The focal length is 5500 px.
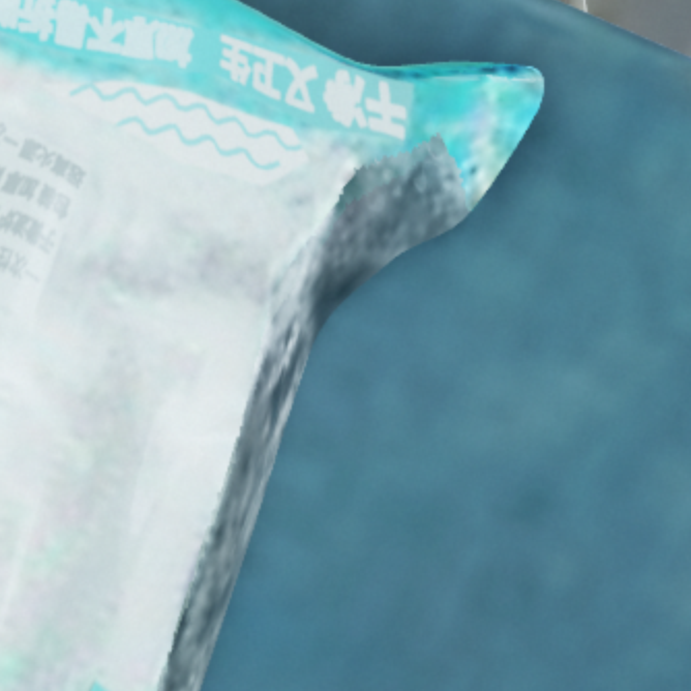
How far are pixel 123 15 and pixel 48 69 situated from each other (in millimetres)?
20

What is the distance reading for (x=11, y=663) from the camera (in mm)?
1103

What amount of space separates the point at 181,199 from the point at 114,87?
27 millimetres

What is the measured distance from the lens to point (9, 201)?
1109 mm

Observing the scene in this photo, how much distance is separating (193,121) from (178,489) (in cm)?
7.6

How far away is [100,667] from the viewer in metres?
1.109

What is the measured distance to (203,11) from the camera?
1129 millimetres

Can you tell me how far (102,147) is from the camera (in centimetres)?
111.4

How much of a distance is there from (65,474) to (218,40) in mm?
96

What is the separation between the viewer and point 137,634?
1.110 metres

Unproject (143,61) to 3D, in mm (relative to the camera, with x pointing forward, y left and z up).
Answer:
(1121, 41, 58)

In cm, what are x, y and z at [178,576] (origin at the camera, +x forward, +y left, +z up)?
(111.1, 3.4, -4.7)

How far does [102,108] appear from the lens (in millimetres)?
1116

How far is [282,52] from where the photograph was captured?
1133 mm

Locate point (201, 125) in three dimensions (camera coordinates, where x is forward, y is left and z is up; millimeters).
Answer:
(1121, 29, 45)

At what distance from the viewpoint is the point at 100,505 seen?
1.107 meters
